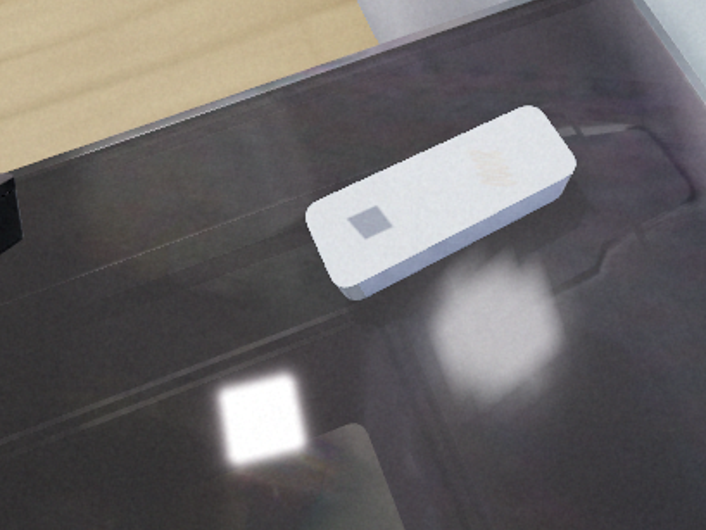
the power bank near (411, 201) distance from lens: 20.2in
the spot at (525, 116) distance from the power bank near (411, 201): 3.8in
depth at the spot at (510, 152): 20.5in
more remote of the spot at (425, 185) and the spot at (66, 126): The spot at (66, 126)
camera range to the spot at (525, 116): 21.0in
